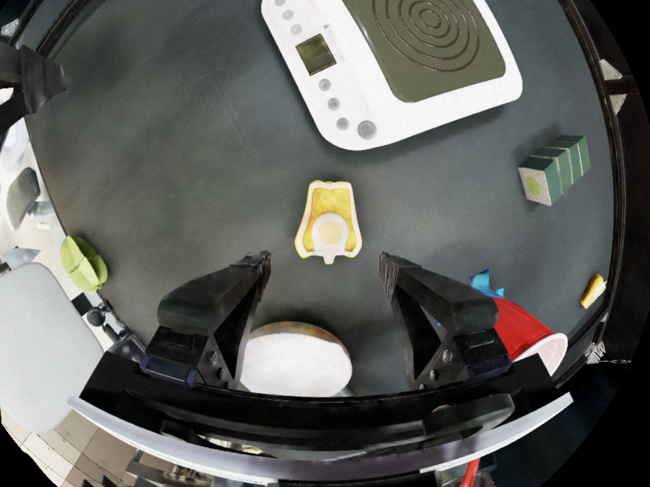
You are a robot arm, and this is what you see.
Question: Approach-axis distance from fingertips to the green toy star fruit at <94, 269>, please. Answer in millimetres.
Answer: 27 millimetres

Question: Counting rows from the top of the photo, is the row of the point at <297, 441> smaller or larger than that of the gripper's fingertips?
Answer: Larger

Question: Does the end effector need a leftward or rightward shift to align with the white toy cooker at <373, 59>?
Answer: Right

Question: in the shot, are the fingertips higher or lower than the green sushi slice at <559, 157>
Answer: Lower

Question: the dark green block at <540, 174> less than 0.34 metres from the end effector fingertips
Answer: Yes

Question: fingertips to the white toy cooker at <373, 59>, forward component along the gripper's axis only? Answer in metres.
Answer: 0.050 metres

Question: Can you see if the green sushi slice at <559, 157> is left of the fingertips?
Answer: No

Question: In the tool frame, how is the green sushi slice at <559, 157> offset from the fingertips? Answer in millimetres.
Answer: Right 217 millimetres, up 75 millimetres, forward 36 millimetres

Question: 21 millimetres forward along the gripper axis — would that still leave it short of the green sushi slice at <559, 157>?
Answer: Yes

